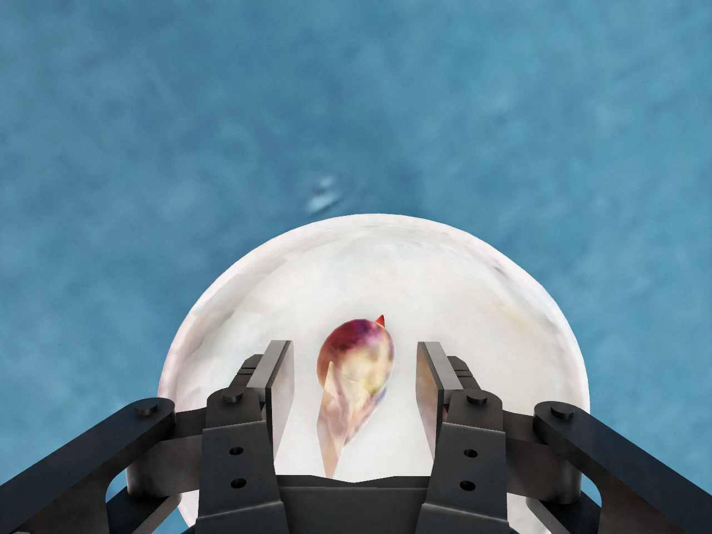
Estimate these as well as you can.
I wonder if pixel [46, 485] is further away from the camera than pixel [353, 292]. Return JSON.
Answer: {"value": false}
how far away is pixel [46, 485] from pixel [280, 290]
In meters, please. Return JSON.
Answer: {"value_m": 0.085}
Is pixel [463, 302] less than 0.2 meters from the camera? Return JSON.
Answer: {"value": true}
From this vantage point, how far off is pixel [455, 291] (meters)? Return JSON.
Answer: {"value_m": 0.153}
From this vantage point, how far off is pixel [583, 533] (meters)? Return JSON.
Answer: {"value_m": 0.097}
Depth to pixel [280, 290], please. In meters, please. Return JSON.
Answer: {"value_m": 0.155}
